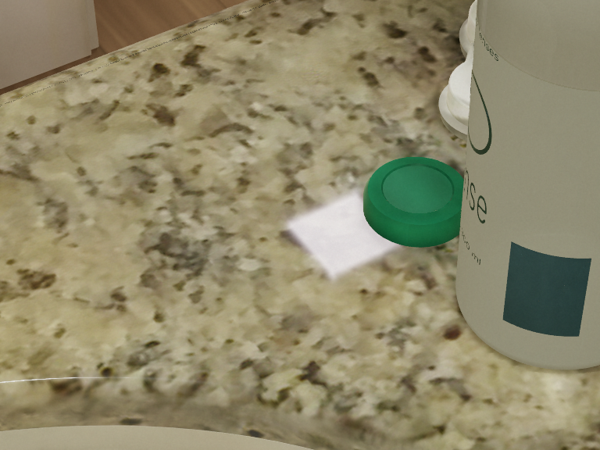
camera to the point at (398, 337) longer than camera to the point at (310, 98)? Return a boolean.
false
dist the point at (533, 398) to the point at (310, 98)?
approx 140mm
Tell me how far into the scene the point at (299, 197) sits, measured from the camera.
I'd say 520mm.
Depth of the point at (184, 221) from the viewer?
The camera is 513mm from the point at (184, 221).
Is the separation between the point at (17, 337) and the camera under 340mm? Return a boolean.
false
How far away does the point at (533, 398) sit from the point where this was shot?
That's 463mm.
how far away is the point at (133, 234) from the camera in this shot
That's 509mm.
